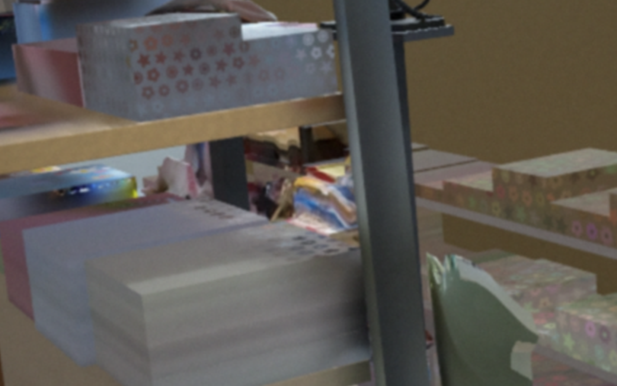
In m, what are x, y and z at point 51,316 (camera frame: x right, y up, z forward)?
(-0.260, -0.125, 1.313)

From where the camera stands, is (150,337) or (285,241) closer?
(150,337)

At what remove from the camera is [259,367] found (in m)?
1.137

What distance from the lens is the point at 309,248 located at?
3.894 feet

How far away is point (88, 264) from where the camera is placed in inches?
47.71

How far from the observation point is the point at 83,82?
3.887ft

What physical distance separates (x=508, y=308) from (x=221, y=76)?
31.4 cm

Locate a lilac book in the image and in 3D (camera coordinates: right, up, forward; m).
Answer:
(181,217), at (-0.133, -0.026, 1.351)

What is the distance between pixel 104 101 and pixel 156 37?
10.8 centimetres

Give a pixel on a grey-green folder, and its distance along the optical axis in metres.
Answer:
(504, 341), 0.973 metres

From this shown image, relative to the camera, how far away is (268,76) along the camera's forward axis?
3.635 ft

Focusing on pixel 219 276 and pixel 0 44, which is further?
pixel 0 44

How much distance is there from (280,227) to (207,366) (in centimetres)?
21.2

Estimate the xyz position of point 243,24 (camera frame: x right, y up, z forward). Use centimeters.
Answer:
(-6.7, 17.6, 134.9)

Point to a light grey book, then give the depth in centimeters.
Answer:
[287, 251], 118.4 centimeters

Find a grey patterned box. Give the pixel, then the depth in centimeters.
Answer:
[140,79], 105.8 centimeters

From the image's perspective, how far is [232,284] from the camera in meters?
1.114

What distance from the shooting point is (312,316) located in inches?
45.43

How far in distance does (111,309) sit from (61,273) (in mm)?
102

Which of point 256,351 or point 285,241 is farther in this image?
point 285,241

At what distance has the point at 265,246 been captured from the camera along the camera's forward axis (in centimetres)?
120.9
